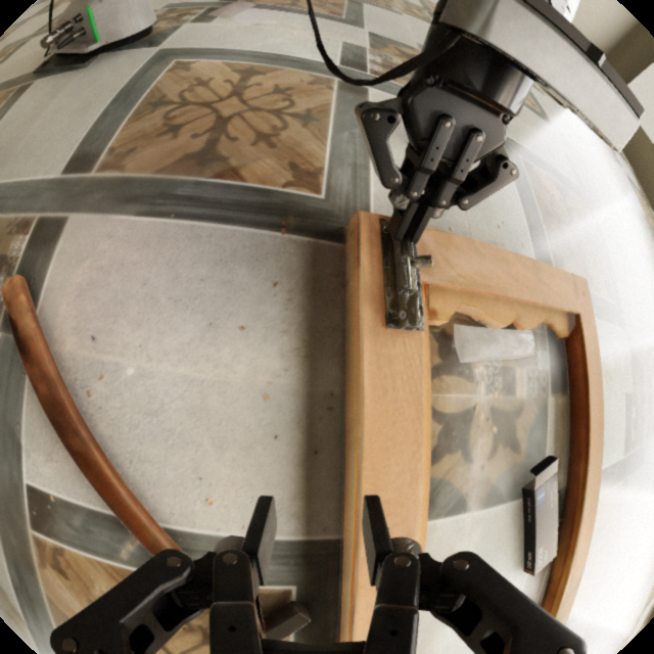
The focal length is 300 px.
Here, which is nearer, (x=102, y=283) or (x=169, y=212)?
(x=102, y=283)

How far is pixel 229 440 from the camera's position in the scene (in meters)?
0.203

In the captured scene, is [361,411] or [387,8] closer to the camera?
[361,411]

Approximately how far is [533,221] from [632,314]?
1.332 ft

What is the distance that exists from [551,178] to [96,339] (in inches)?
29.42

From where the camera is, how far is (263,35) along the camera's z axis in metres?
0.337

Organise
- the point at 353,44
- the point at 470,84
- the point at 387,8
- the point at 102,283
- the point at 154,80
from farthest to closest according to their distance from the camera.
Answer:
the point at 387,8
the point at 353,44
the point at 154,80
the point at 102,283
the point at 470,84

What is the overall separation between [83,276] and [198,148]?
0.169 metres

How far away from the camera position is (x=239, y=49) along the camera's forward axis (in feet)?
1.026

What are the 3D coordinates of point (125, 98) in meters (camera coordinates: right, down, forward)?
(-0.260, -0.294, 0.246)

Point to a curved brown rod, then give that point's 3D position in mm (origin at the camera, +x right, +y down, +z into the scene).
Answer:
[19, 316], at (-252, -9, 155)

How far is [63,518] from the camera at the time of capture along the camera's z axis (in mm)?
145

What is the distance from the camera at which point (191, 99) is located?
26.7cm

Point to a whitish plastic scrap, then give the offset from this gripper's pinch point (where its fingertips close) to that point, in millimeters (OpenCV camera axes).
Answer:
[508,343], offset (191, -67, 152)

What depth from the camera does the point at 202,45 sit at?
301 millimetres

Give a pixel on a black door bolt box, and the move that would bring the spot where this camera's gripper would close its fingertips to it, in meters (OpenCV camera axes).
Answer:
[545, 487], offset (0.248, 0.096, 0.121)

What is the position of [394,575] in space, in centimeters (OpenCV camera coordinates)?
(2.1, 7.5, 6.8)

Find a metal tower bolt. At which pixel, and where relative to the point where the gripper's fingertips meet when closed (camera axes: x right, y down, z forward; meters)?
(404, 258), offset (0.063, -0.138, 0.105)

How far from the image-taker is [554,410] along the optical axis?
29.2cm

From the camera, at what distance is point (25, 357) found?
0.151m

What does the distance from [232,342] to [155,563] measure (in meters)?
0.170
